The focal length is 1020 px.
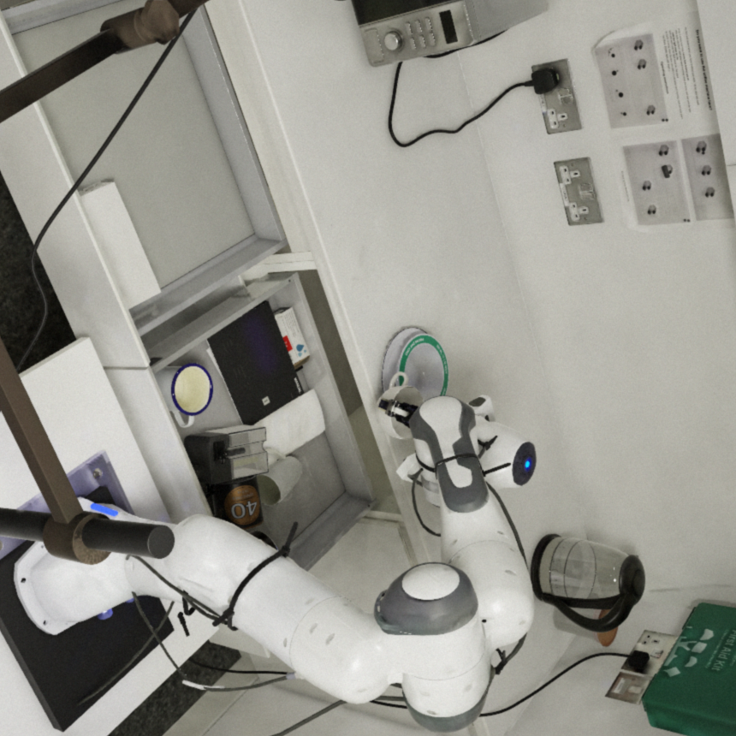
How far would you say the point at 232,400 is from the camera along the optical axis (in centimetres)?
195.8

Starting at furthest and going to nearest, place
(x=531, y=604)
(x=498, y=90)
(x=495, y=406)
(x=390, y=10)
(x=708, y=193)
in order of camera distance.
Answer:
(x=495, y=406), (x=498, y=90), (x=708, y=193), (x=390, y=10), (x=531, y=604)

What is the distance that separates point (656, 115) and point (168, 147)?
3.075 feet

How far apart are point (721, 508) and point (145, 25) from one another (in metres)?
1.86

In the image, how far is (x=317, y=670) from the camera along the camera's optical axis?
3.984 feet

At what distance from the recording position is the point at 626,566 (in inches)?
90.90

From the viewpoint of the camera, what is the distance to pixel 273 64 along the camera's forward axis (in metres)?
1.76

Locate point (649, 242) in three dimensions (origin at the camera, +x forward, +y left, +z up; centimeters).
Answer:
(212.4, -58.6, 26.1)

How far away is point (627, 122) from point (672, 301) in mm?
392

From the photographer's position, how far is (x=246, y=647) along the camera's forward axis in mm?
1884

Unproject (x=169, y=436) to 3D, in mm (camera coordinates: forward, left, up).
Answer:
(1693, 331, -114)

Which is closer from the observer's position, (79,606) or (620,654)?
(79,606)

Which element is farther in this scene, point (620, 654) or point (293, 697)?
point (293, 697)

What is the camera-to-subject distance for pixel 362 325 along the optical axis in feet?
6.40

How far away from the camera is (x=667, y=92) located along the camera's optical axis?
76.73 inches

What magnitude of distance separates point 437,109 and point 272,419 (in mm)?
731

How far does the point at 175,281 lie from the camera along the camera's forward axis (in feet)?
6.07
